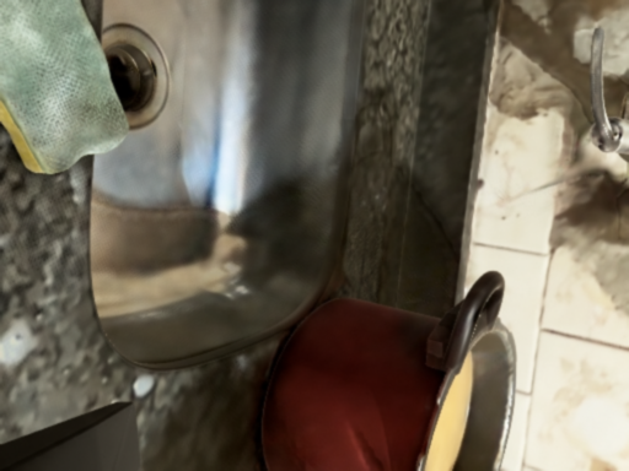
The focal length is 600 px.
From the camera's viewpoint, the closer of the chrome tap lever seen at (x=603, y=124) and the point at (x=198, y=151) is the chrome tap lever seen at (x=603, y=124).
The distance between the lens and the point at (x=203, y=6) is 621 mm.
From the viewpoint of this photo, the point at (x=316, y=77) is 620 mm away.
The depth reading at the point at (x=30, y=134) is 314 mm.
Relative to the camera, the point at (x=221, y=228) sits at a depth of 670 mm.
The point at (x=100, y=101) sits 343 mm from the camera.
